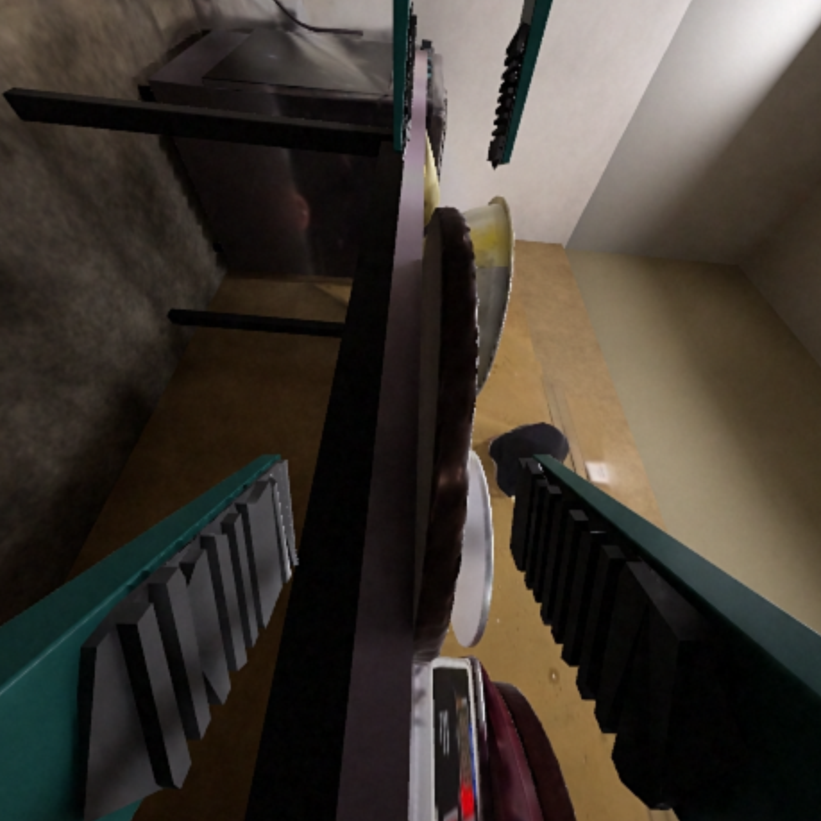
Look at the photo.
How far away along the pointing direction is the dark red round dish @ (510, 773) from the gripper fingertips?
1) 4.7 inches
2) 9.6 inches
1
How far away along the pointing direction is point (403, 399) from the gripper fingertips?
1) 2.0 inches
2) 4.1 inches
2
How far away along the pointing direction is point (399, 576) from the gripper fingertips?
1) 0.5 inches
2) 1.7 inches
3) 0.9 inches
2
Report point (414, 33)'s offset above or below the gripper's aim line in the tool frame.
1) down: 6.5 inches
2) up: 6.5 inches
2
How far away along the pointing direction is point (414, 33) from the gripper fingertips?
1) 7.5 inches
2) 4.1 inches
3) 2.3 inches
2
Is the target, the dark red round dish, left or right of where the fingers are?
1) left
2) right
2
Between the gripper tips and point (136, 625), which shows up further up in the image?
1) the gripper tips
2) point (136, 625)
1
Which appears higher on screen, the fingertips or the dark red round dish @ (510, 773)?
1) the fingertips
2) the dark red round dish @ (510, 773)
1
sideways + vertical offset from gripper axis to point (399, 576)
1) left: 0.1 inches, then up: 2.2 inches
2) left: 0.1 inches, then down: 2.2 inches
2
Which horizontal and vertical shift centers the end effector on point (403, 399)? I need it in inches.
left: 0.1 inches, then up: 0.3 inches
